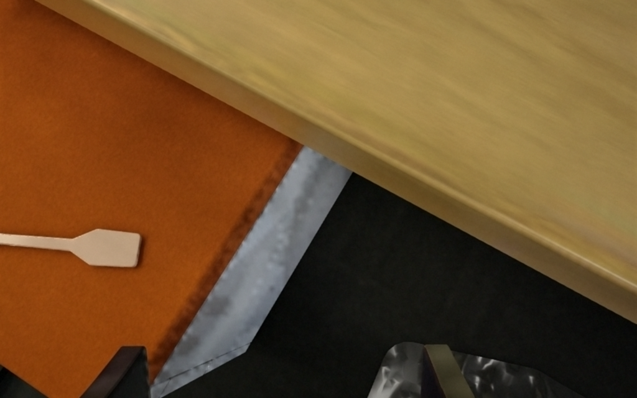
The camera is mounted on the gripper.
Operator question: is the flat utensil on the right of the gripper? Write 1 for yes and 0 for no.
0
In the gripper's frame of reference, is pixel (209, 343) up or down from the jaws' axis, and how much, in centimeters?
13.9 down
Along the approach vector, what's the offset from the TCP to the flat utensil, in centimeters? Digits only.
13.6
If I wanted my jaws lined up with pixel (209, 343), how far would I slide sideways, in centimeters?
9.3 to the left
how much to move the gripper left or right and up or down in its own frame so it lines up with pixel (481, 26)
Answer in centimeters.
6.8 to the right / 11.0 up
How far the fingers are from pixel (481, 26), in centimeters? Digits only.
13.2
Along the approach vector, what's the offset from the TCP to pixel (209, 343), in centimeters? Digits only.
24.5
